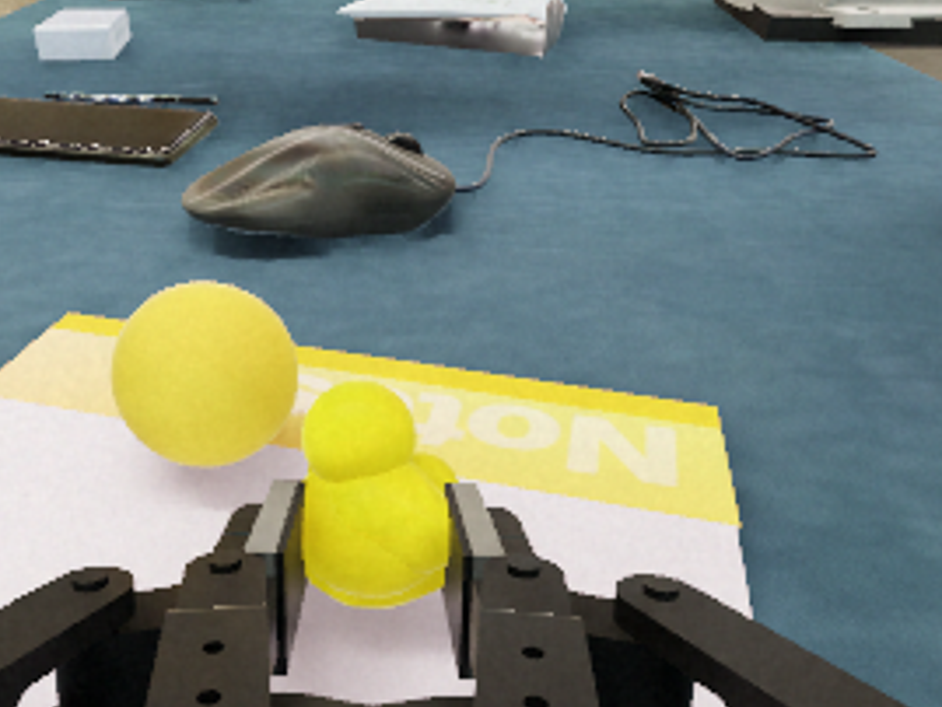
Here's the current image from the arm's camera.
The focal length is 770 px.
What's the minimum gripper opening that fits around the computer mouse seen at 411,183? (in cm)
4.4
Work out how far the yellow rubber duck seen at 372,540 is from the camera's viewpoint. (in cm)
14.3
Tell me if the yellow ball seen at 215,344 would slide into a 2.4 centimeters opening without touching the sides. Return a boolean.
False
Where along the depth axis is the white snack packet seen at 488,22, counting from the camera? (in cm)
57.7
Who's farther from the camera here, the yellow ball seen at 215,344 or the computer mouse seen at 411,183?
computer mouse
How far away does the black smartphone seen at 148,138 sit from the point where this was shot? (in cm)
39.9
